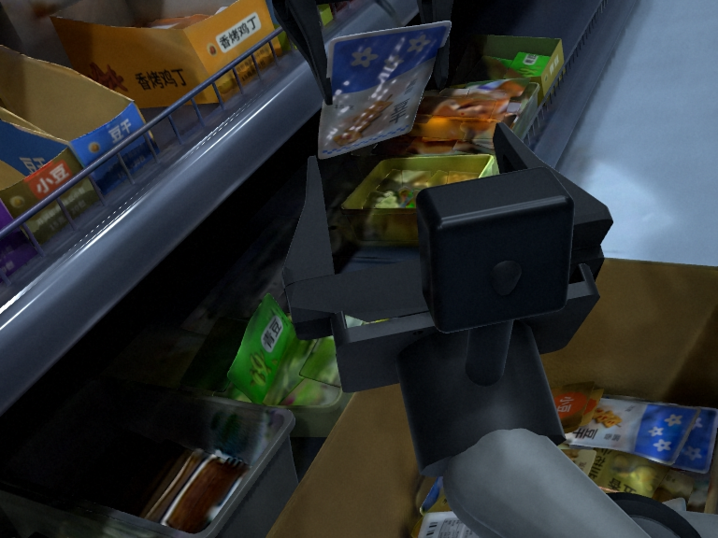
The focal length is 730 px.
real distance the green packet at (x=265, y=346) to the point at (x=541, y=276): 61.9cm.
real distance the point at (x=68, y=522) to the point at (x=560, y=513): 57.7cm.
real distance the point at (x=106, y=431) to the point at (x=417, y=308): 68.0cm.
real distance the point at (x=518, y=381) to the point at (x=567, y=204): 8.7cm.
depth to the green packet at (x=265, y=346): 80.7cm.
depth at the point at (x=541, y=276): 21.3cm.
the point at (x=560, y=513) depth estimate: 23.4cm.
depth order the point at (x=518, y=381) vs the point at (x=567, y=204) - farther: The point at (x=518, y=381).
